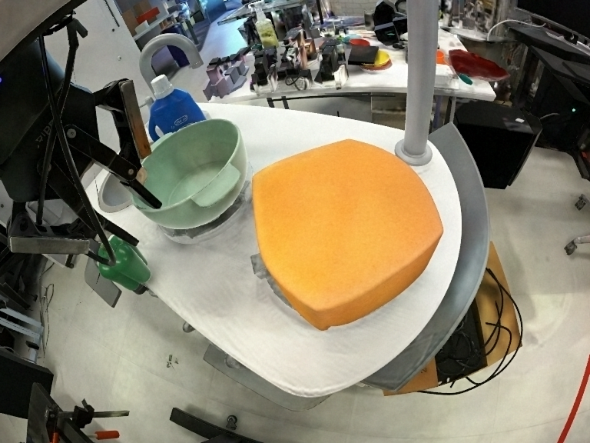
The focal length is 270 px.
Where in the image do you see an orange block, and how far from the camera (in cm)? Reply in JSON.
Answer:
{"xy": [376, 225], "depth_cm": 14.1}

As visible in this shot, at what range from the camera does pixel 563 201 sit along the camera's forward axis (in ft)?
3.266

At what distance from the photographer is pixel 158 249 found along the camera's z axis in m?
0.276

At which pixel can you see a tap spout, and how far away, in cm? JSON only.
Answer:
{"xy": [164, 39], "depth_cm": 29.3}

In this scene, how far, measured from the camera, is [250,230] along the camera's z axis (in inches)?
10.29

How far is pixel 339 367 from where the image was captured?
175 millimetres

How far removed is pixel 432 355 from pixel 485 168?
47.81 inches

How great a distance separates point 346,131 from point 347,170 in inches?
6.67

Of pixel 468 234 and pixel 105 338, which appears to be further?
pixel 105 338

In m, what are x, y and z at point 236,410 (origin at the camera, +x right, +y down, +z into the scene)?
(-0.244, 0.783, 0.898)

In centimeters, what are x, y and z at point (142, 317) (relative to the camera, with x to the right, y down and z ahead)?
(-82.5, 51.7, 121.7)

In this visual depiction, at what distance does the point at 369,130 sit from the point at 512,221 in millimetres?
1262

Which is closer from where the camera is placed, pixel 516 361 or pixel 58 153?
pixel 58 153

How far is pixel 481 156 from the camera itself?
101.6cm

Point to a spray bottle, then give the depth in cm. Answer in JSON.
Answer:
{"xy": [266, 24], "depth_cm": 107.9}

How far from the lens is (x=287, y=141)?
32.5 centimetres

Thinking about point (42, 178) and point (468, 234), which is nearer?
point (42, 178)

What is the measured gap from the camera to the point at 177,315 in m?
1.185

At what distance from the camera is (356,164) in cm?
16.9

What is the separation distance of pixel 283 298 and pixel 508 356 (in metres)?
1.156
